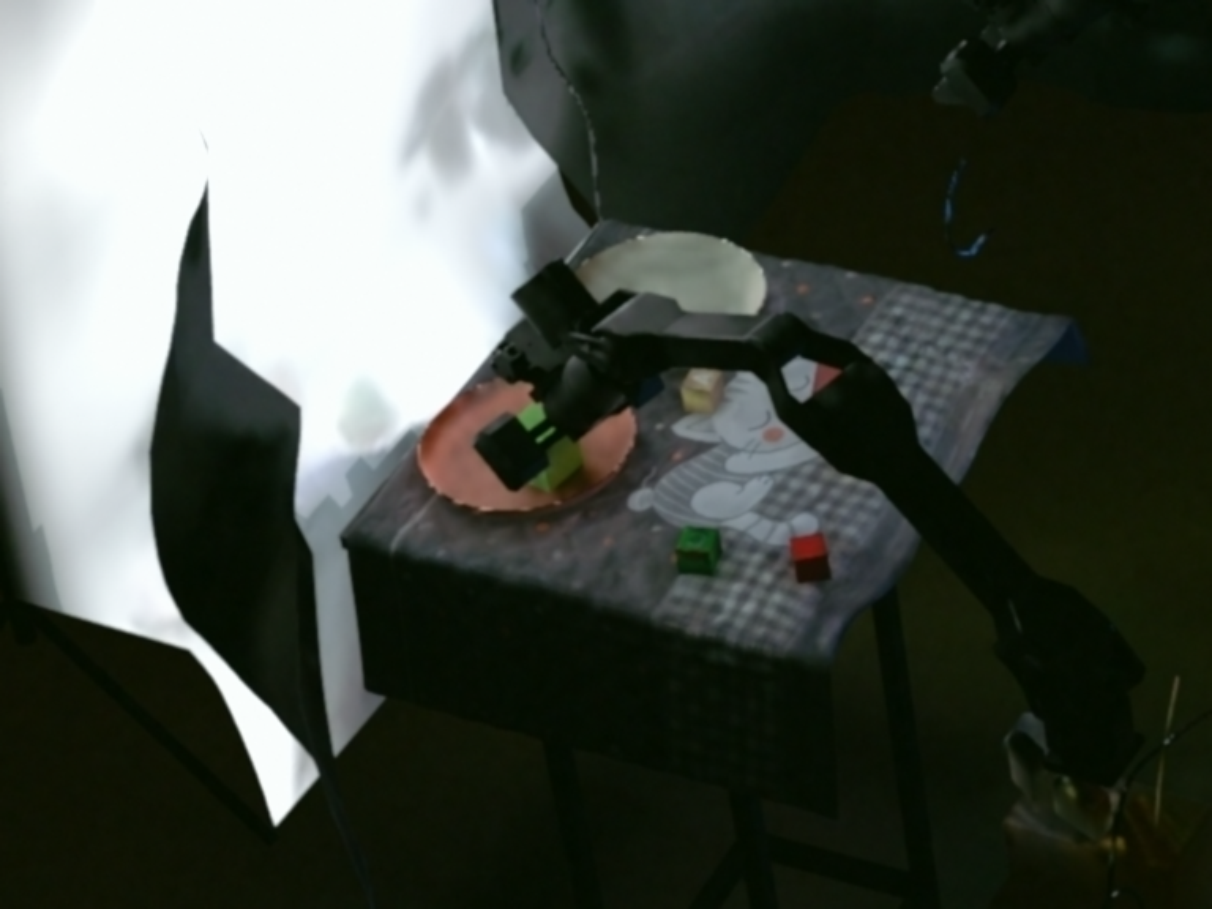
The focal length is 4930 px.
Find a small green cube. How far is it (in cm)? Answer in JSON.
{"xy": [692, 546], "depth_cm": 428.9}
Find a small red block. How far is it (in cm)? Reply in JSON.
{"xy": [805, 551], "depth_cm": 426.4}
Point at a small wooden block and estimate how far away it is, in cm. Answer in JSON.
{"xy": [701, 384], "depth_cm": 446.7}
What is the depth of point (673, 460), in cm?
443.3
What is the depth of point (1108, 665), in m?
4.039
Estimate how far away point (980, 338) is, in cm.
450.6
